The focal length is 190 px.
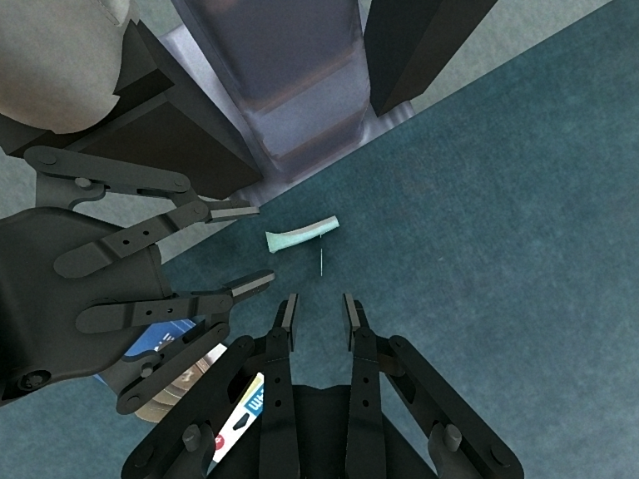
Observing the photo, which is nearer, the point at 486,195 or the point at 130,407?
the point at 130,407

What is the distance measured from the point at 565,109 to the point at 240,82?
39.7 centimetres

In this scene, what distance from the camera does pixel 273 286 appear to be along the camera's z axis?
0.697 ft

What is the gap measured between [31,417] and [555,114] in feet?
2.25

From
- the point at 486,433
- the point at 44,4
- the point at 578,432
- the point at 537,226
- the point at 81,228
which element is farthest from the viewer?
the point at 578,432

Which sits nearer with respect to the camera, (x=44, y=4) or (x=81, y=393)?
(x=44, y=4)

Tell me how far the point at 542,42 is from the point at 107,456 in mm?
674

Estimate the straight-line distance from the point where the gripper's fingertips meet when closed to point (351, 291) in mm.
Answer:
70

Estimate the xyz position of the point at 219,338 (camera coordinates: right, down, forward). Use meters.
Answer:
(-0.068, 0.067, 0.127)

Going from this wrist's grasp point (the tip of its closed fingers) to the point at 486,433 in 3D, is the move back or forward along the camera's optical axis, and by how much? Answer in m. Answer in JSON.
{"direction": "back", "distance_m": 0.082}

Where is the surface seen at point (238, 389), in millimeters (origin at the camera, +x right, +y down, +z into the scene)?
(-44, 81, 102)

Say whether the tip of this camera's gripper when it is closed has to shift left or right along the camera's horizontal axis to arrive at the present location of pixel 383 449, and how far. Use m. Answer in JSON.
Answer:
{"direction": "right", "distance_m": 0.020}

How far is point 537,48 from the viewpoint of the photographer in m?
0.19

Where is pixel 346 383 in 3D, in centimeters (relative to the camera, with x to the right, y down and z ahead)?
(3.2, 17.1, 22.4)

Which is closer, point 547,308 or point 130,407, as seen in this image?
point 130,407

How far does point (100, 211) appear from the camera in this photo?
3.009 feet

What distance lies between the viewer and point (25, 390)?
0.08 m

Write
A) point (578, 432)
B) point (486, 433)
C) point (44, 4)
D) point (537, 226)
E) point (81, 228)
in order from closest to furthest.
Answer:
point (486, 433) < point (81, 228) < point (44, 4) < point (537, 226) < point (578, 432)

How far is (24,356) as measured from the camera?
78 mm

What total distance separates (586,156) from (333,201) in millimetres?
273

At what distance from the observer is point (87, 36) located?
5.96 inches

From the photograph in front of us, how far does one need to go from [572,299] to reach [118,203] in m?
1.47

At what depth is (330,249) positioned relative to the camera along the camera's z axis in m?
0.21

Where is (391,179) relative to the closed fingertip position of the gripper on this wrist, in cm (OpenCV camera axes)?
(7.6, -11.9, 4.9)

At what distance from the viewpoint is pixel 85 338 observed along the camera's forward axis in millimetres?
89

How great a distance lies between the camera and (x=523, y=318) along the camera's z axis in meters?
0.22

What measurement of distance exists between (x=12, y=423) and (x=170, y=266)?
28.3cm
